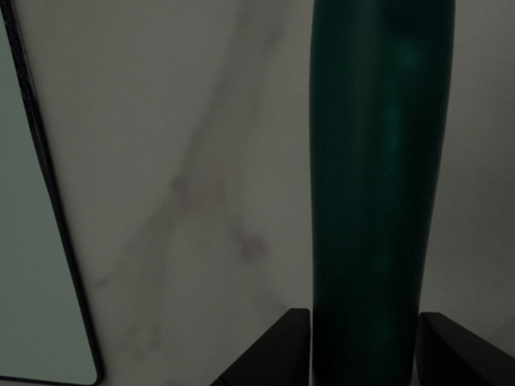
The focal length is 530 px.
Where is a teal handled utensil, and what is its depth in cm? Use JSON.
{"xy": [410, 5], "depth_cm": 7.7}
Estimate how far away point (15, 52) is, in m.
0.312
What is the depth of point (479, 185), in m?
0.268
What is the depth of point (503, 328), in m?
0.284
